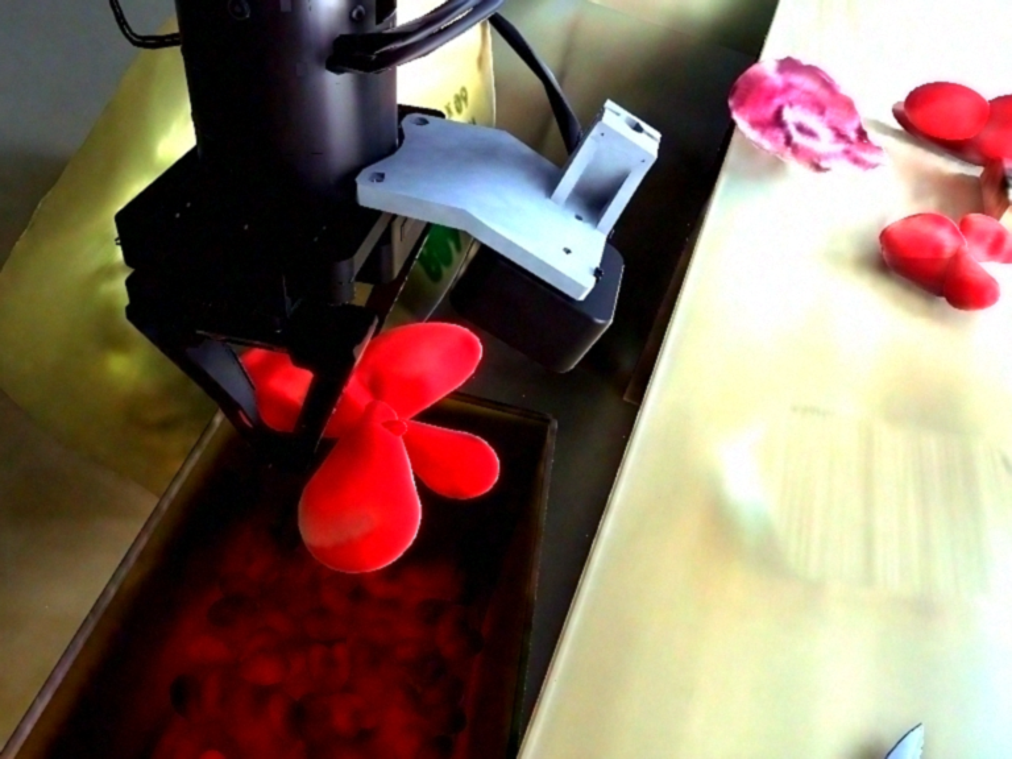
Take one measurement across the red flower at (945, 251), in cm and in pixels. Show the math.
Physical size ≈ 6.9 cm
Edge pixels: (944, 297), (946, 217)
Apparent size = √((946 − 944)² + (297 − 217)²) = 80 px
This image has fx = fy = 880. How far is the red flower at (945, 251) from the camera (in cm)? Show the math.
Depth = focal length × physical size / apparent size = 880 × 6.9 / 80 = 75.9 cm
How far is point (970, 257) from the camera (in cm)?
73.4
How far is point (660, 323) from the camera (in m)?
1.63
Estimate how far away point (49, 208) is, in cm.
170.8
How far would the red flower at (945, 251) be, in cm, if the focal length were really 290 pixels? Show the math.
Depth = focal length × physical size / apparent size = 290 × 6.9 / 80 = 25.0 cm
